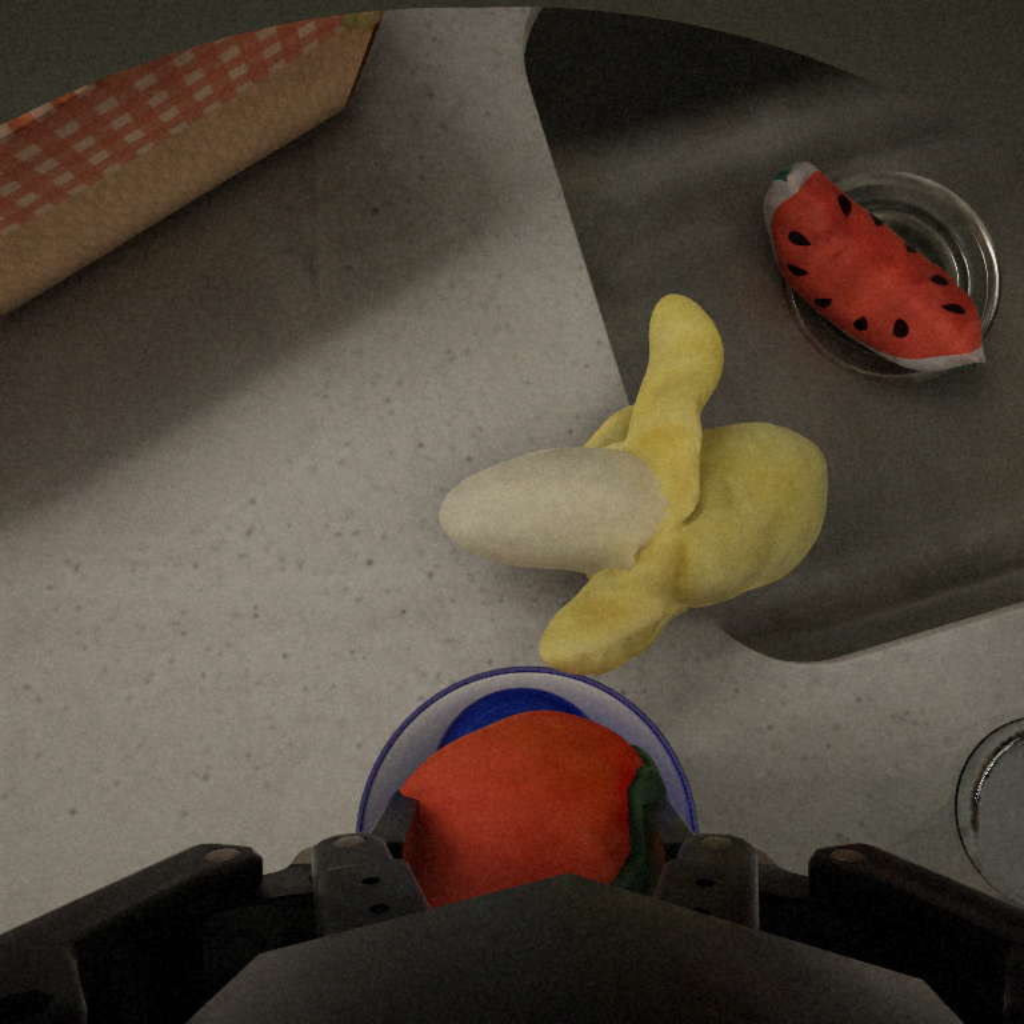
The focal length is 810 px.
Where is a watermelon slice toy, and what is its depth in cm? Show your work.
Location: (815, 231)
Opposite edges: (765, 198), (975, 367)
Span in pixels = √((975 - 765)² + (367 - 198)²) = 270 px
Real span ≈ 12.8 cm
Depth = focal length × real span / span in pixels = 810 × 12.8 / 270 = 38.4 cm
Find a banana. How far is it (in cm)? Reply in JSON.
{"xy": [624, 494], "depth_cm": 20.7}
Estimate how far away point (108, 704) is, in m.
0.26
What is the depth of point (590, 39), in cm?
34.4
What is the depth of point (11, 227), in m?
0.22
